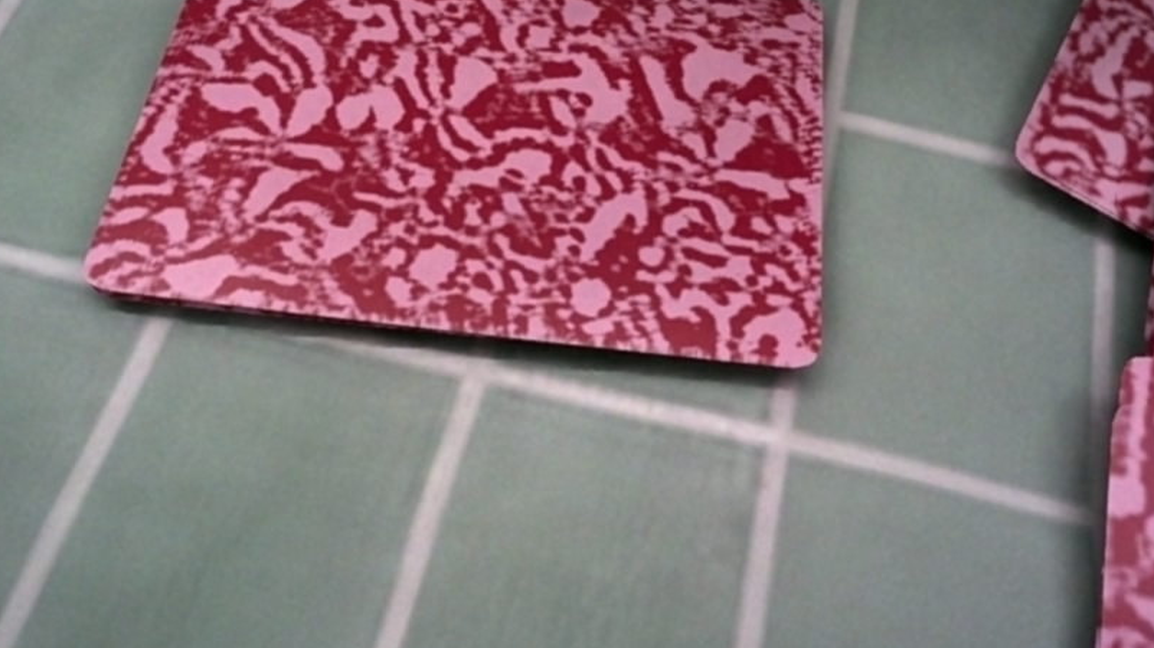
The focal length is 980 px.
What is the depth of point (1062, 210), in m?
0.134
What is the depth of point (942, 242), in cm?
13.1
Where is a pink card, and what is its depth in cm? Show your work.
Pixel: (265, 180)
Opposite edges: (144, 105), (822, 186)
Span in the image = sqrt((822 - 144)^2 + (186 - 105)^2) = 683 px
Actual span: about 8.7 cm
Distance from the camera = focal length * actual span / span in the image = 980 * 8.7 / 683 = 12.5 cm
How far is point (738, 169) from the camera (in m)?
0.127
